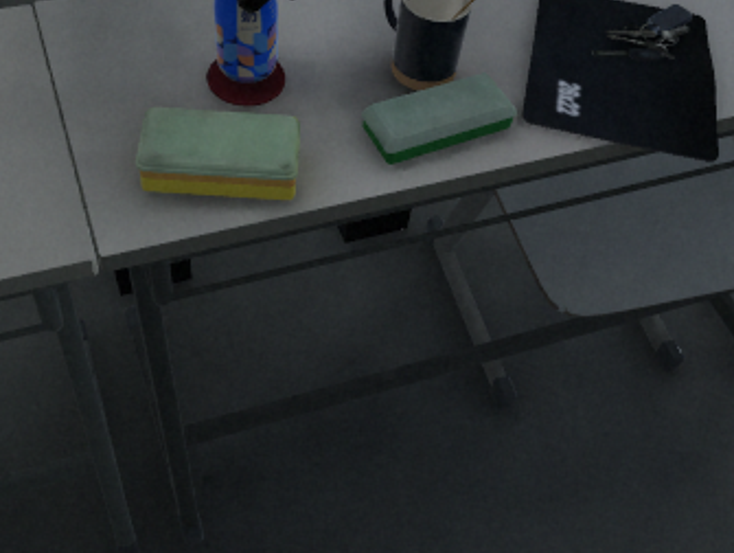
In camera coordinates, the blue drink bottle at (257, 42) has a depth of 100 cm.
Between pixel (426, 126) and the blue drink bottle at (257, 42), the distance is 20 cm.
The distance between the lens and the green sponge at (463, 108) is 102 cm.
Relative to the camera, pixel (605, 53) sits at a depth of 113 cm.
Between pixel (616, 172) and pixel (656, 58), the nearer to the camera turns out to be pixel (656, 58).
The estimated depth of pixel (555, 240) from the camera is 142 cm.
